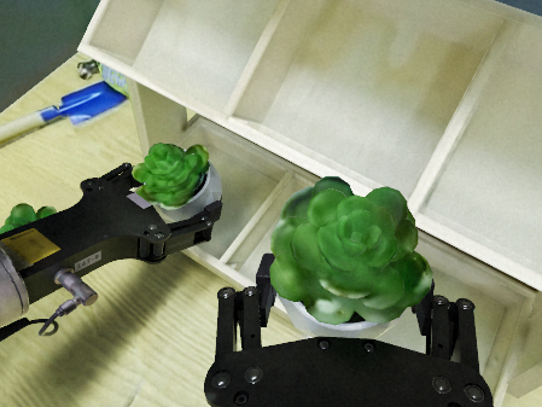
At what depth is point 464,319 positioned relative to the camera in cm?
13.9

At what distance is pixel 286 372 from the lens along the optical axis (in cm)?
12.4

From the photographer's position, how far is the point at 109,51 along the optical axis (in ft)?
0.992

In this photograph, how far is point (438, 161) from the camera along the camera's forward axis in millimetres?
193

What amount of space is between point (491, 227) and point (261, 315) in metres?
0.158

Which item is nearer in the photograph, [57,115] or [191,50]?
[191,50]

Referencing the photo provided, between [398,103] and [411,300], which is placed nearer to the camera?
[411,300]

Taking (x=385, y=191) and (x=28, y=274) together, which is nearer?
(x=385, y=191)

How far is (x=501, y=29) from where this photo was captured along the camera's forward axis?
0.183m

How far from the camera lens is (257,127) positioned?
0.277 metres

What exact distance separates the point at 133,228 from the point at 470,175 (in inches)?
9.49

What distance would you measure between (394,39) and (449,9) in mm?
47

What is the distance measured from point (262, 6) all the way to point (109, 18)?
0.113 meters

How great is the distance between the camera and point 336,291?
12.5cm

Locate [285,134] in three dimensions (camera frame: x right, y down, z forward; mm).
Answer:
(13, -51, 273)

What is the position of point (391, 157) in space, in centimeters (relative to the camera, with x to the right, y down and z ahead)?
(8.4, -3.2, 24.3)

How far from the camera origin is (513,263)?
177 millimetres
